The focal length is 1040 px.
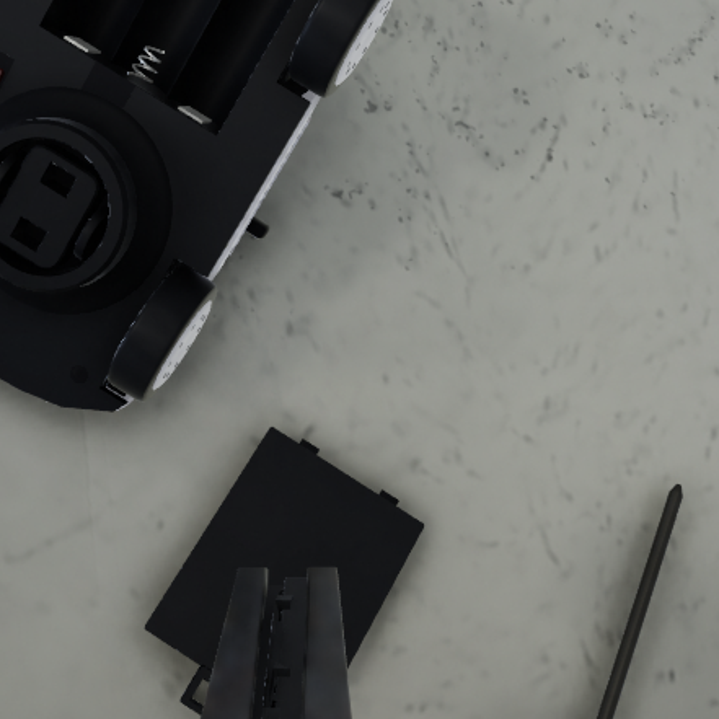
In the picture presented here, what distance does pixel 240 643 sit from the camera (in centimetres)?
12.7

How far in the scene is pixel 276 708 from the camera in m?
0.116

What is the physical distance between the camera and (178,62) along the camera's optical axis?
0.743ft

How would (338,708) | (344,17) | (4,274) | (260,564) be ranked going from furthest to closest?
(260,564) > (4,274) > (344,17) > (338,708)

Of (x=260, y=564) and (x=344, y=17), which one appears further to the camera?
(x=260, y=564)

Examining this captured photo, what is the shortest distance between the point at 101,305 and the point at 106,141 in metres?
0.037

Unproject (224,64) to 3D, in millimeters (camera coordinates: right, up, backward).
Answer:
(-30, 66, -227)

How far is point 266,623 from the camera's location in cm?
13.2

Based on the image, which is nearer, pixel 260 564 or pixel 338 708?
pixel 338 708

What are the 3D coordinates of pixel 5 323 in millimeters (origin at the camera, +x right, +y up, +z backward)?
(-79, 8, -232)

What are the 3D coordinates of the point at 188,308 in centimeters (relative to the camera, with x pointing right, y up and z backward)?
(-3.6, 1.1, -22.0)

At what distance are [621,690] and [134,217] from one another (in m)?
0.158

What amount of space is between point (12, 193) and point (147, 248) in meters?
0.030

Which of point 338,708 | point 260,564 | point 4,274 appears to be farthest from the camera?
point 260,564

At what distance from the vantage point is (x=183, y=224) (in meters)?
0.222

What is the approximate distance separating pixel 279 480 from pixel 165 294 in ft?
0.191

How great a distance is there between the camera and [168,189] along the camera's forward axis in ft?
0.723

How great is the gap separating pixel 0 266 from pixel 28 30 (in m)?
0.051

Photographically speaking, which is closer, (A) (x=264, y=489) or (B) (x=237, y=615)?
(B) (x=237, y=615)

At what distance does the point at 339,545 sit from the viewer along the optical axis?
0.253 meters

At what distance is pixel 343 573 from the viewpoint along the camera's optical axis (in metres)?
0.251

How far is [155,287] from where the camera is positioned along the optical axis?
22.7cm
